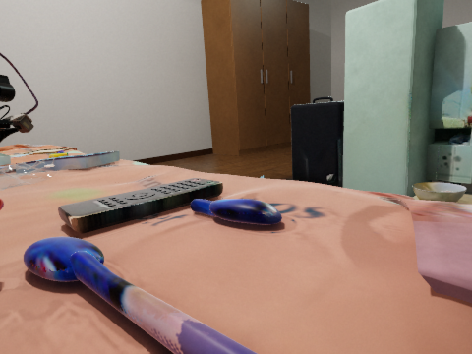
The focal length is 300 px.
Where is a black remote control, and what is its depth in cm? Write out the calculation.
Position in the image: (155, 198)
Edges: (63, 221), (223, 187)
Size in the image = √((223 - 63)² + (221 - 187)²) = 164 px
Actual size ≈ 16.5 cm
Depth = focal length · actual size / size in the image = 300 · 16.5 / 164 = 30.2 cm
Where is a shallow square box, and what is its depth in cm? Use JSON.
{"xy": [109, 155], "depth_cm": 73.7}
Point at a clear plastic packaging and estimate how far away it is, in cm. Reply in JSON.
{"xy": [46, 167], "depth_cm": 54.0}
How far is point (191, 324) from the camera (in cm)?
9.9
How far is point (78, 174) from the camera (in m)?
0.584
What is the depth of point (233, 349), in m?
0.087
